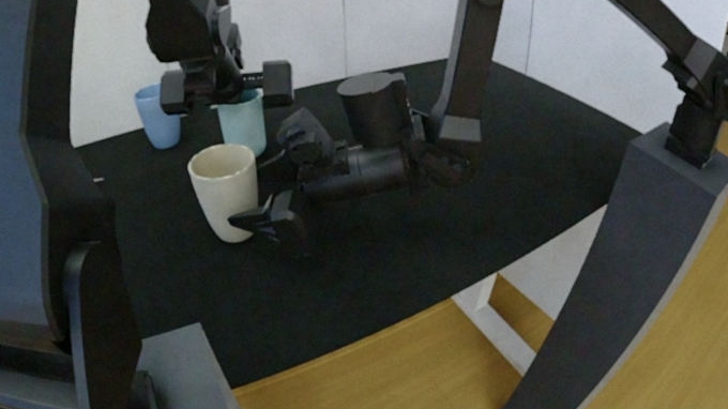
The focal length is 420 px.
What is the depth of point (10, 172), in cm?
12.5
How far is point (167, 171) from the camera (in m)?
0.67
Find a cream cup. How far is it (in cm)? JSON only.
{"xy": [216, 183], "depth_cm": 44.9}
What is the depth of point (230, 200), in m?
0.47
